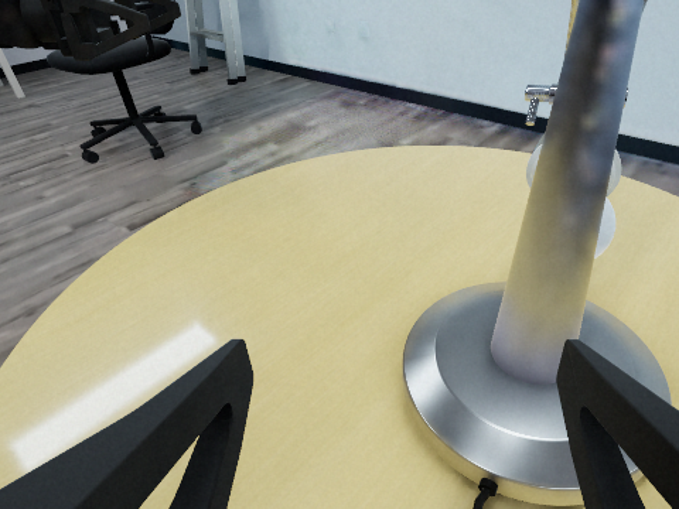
Quick one: depth of the point at (242, 301)?
Answer:
37.3 cm
Find the distance between the point at (416, 250) and the camera.
Answer:
40.3 cm
Need to know the nearer one: the point at (555, 440) or the point at (235, 279).
Answer:
the point at (555, 440)
How far away does the point at (624, 501) sit from the point where this was shot?
Answer:
8.4 cm
